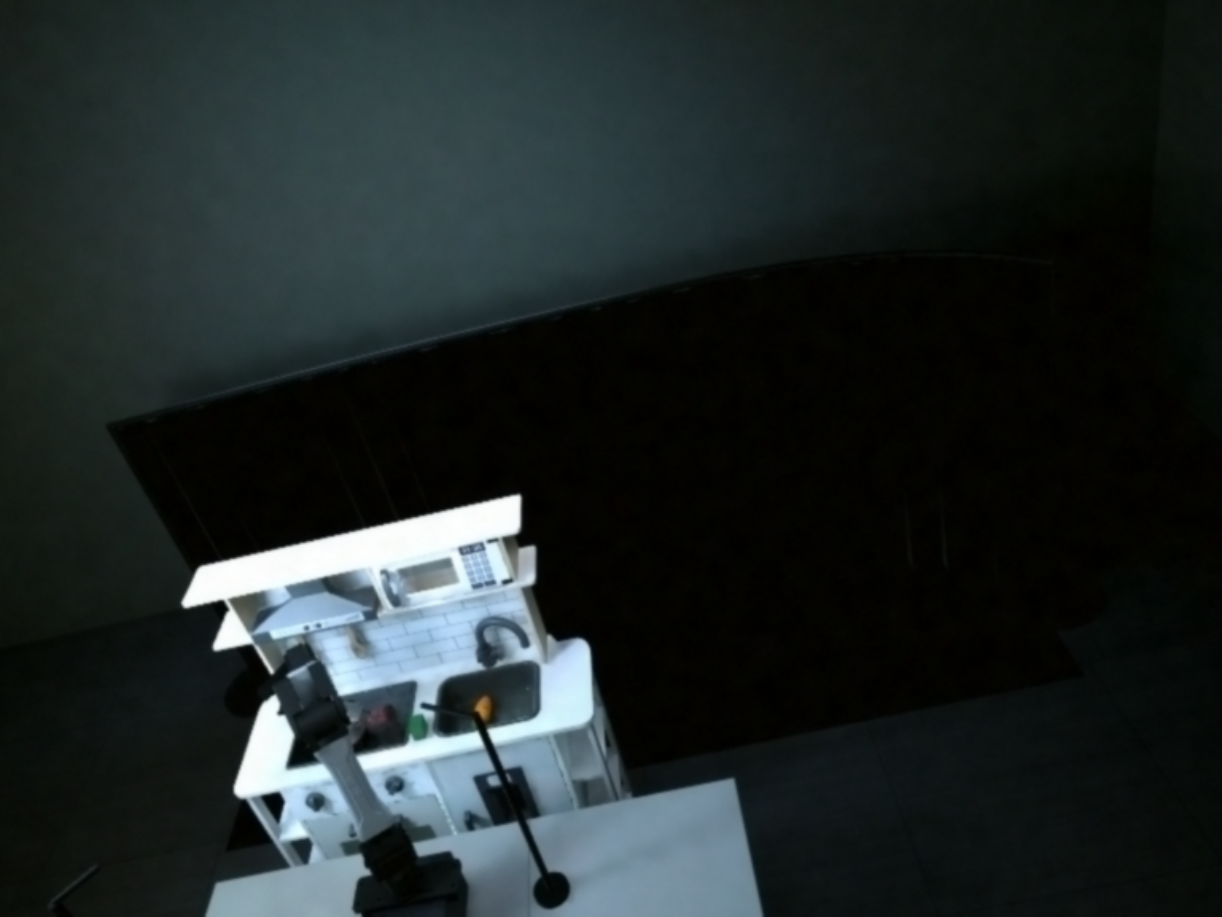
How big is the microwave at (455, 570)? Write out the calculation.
Actual size ≈ 25.8 cm
Edges: (380, 587), (504, 560)
Size in the image = √((504 - 380)² + (587 - 560)²) = 127 px
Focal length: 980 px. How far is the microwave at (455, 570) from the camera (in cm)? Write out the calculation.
Depth = focal length × actual size / size in the image = 980 × 25.8 / 127 = 199.1 cm
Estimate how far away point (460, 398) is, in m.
2.766
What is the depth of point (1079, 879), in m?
2.099
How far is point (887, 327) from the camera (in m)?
2.611
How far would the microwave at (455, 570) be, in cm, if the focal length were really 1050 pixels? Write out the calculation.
Depth = focal length × actual size / size in the image = 1050 × 25.8 / 127 = 213.3 cm
